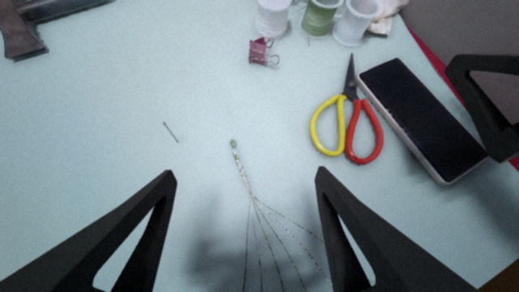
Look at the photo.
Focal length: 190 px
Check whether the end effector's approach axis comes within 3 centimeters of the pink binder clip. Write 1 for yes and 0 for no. 1
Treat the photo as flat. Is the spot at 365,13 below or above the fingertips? above
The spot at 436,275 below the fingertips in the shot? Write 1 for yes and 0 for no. 1
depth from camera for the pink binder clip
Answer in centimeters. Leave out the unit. 24.9
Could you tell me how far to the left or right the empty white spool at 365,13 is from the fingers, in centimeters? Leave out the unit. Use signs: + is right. 16.1
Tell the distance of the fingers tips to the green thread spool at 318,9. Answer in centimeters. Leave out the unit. 25.3
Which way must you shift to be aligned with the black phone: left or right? right
